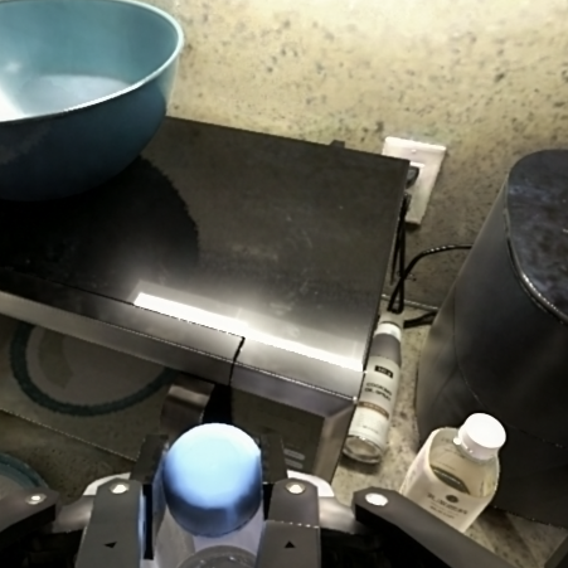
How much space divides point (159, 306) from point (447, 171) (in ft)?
1.357

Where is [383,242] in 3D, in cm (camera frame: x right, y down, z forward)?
(8.3, -3.9, 45.2)

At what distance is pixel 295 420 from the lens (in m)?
0.363

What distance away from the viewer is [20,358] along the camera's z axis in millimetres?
436

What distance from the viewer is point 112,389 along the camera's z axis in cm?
42.2

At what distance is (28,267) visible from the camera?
15.68 inches

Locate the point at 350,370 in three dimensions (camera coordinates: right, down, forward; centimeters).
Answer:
(4.2, 6.0, 35.2)

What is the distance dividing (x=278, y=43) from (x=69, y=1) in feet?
0.783

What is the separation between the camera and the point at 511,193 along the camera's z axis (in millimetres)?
483

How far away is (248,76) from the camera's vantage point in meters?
0.597

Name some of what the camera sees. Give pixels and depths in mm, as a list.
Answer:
- blue bowl (27, 102): 533 mm

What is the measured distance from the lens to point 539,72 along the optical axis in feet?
1.715

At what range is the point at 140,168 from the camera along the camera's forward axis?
508 mm
